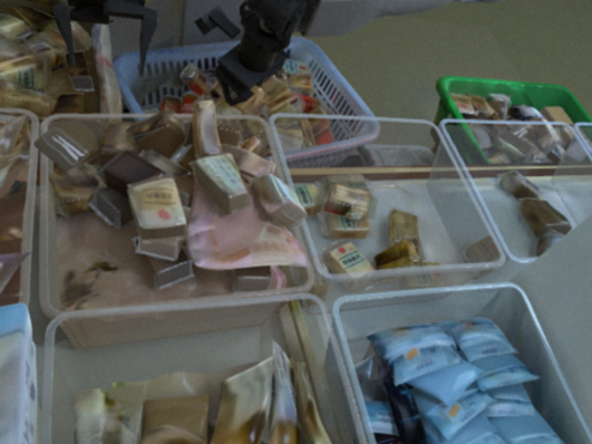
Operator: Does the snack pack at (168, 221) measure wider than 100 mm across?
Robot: no
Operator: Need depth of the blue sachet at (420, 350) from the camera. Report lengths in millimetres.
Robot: From the look of it, the blue sachet at (420, 350) is 759 mm from the camera.
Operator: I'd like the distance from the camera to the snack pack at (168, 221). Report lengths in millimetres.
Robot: Measured from the camera, the snack pack at (168, 221) is 642 mm away.
